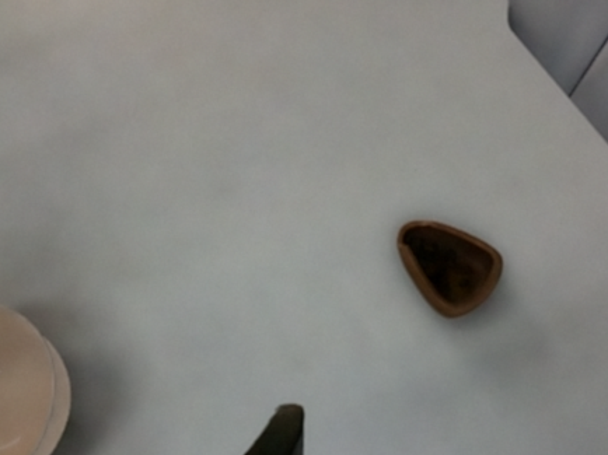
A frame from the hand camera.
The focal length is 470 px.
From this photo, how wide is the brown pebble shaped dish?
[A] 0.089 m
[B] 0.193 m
[A]
